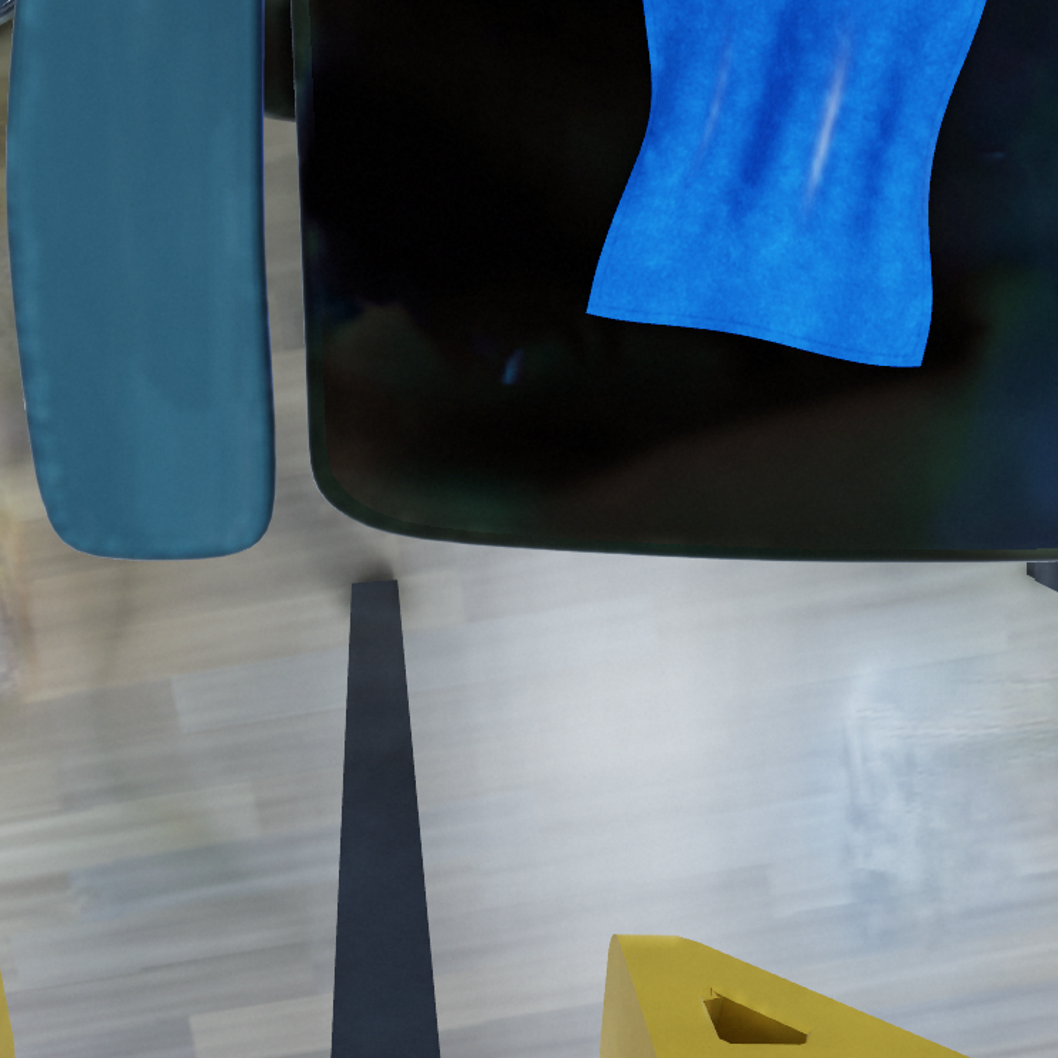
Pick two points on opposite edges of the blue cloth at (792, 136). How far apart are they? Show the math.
Physical size ≈ 14.1 cm
Opposite edges: (650, 111), (932, 161)
Apparent size = √((932 − 650)² + (161 − 111)²) = 286 px
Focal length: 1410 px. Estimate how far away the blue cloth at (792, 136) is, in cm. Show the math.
Distance = focal length × physical size / apparent size = 1410 × 14.1 / 286 = 69.5 cm
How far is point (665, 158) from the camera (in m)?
0.698
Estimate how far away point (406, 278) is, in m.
0.705
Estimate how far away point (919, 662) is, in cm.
132.2
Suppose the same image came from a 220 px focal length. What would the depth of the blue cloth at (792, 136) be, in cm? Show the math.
Distance = focal length × physical size / apparent size = 220 × 14.1 / 286 = 10.8 cm
